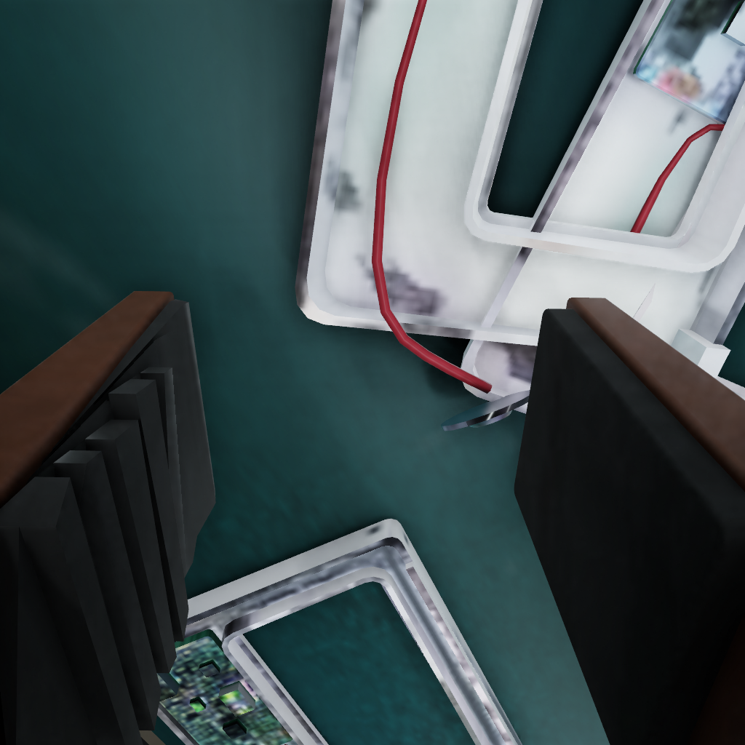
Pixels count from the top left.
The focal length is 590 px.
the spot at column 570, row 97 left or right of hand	Right.
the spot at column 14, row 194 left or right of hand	Left.
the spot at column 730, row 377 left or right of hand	Right.
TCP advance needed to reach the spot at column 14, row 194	0.027 m.
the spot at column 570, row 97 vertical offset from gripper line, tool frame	0.032 m up.
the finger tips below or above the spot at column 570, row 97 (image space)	Below.
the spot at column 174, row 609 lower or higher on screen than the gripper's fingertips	Lower.
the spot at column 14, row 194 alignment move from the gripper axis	0.050 m left, 0.020 m up.
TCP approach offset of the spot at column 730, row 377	0.031 m.
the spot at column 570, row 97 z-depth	0.083 m.
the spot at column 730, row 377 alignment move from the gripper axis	0.065 m right, 0.013 m down.
